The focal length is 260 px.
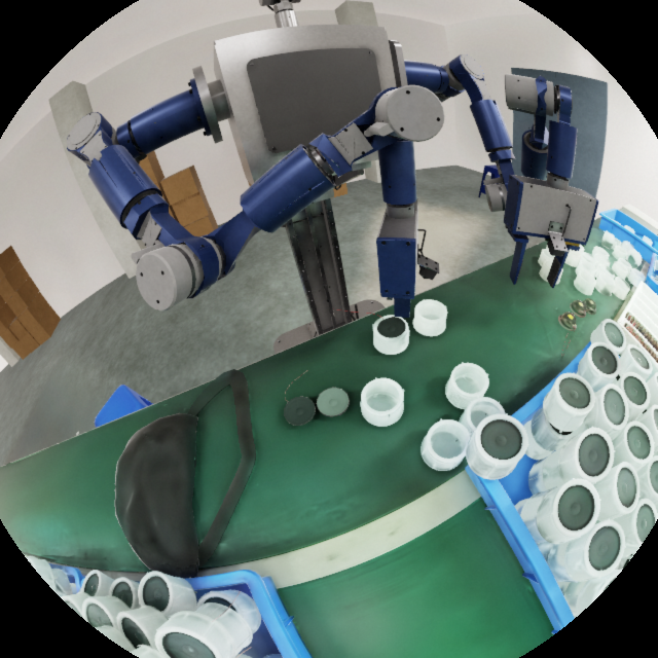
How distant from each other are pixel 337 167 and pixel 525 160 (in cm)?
36.7

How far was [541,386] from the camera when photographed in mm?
347

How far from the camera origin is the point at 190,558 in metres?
0.228

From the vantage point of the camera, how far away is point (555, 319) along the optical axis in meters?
0.432

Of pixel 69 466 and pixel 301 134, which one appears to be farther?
pixel 69 466

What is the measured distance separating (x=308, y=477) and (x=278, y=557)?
130mm

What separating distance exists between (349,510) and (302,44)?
2.205 ft

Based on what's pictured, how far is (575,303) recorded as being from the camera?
0.425 metres

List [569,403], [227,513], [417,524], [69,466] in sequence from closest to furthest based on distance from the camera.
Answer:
[569,403], [417,524], [227,513], [69,466]

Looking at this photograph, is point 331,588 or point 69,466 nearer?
point 331,588

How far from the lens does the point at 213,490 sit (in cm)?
33.2

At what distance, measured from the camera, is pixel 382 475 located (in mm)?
320

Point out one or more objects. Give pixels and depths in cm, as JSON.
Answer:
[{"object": "white plastic cup", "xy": [450, 441], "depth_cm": 32.3}, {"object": "blue tray", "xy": [508, 492], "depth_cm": 24.9}, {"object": "black shoulder bag", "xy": [162, 539], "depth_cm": 24.3}]

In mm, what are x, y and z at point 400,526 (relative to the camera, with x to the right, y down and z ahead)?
(92, 255, 262)

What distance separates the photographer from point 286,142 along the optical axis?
324 millimetres

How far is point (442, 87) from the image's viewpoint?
364 millimetres

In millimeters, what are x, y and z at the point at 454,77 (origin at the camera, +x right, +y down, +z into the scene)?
(276, -551, 335)

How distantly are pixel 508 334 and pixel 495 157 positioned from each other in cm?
37.3
